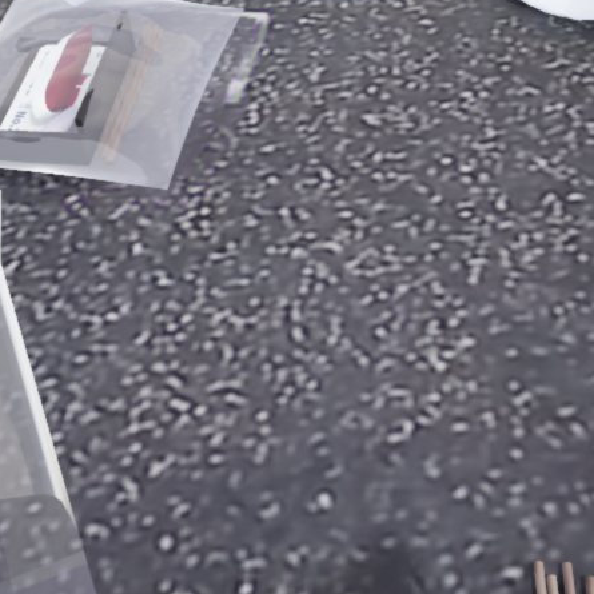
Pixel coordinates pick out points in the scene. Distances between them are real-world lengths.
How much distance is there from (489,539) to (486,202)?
4.27 inches

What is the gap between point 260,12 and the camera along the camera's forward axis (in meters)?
0.351

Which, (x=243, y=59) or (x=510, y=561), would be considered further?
(x=243, y=59)

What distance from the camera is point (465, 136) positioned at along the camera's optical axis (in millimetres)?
298

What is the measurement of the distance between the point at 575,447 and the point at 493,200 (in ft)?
0.282

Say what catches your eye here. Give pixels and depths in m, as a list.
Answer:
- sealed bag (87,95): 0.292 m

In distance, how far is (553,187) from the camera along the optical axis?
281 mm

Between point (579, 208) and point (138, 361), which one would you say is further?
point (579, 208)

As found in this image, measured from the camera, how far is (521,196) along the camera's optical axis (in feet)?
0.915

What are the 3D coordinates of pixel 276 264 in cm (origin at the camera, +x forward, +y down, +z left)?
(26.6, -0.9, 0.5)

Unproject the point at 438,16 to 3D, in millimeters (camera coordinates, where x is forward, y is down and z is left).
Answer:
(344, -101, -51)

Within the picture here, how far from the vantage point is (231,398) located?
23.7 centimetres

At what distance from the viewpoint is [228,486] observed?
0.722ft

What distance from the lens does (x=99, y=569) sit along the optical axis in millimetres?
208

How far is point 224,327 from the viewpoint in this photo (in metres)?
0.252

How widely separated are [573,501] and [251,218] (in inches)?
4.80

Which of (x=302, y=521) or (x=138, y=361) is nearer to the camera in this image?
(x=302, y=521)

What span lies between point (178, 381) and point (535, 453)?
89 mm
